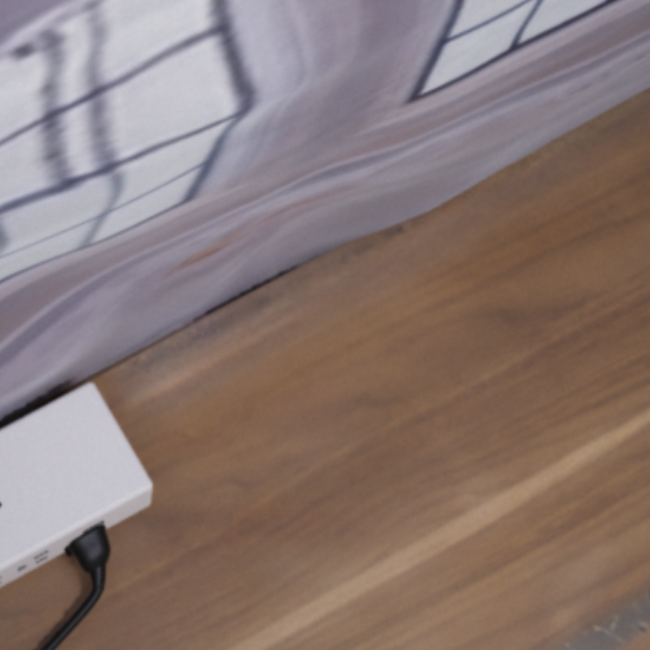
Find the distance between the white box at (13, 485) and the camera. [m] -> About 1.32m.
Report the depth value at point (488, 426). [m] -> About 1.41m.
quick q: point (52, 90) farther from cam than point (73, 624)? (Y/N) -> N.
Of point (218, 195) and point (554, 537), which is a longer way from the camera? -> Point (554, 537).
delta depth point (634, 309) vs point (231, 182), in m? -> About 0.32m.
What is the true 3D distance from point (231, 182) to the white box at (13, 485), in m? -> About 0.29m.
